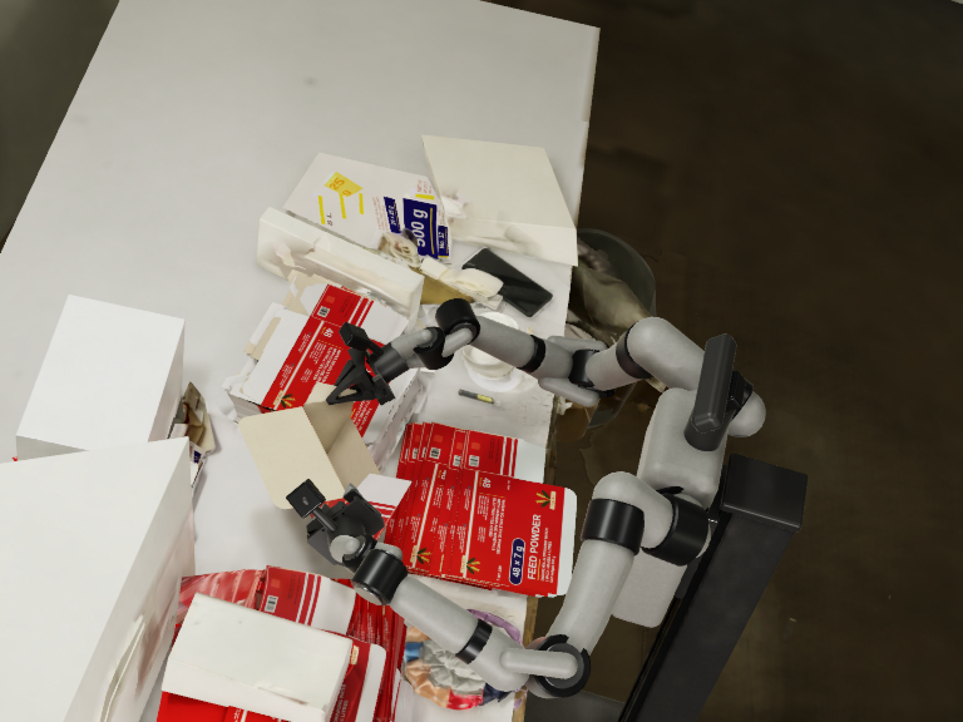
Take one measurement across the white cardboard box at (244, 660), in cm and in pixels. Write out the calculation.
Real span ≈ 25.0 cm
Edge pixels: (175, 639), (339, 690)
Span in the image = √((339 - 175)² + (690 - 639)²) = 172 px
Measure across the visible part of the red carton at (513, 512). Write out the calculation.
Real span ≈ 20.8 cm
Edge pixels: (457, 505), (575, 520)
Span in the image = √((575 - 457)² + (520 - 505)²) = 119 px
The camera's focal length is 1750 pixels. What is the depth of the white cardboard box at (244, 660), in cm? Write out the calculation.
Distance from the camera = focal length · real span / span in the image = 1750 · 25.0 / 172 = 254.4 cm
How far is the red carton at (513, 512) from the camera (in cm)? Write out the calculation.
Distance from the camera = focal length · real span / span in the image = 1750 · 20.8 / 119 = 305.9 cm
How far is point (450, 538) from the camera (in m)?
3.00
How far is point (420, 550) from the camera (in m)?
2.98
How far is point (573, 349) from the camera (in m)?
3.04
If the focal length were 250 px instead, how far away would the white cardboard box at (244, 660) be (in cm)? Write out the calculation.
Distance from the camera = focal length · real span / span in the image = 250 · 25.0 / 172 = 36.3 cm
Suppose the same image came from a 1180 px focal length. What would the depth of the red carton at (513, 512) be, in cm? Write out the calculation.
Distance from the camera = focal length · real span / span in the image = 1180 · 20.8 / 119 = 206.3 cm
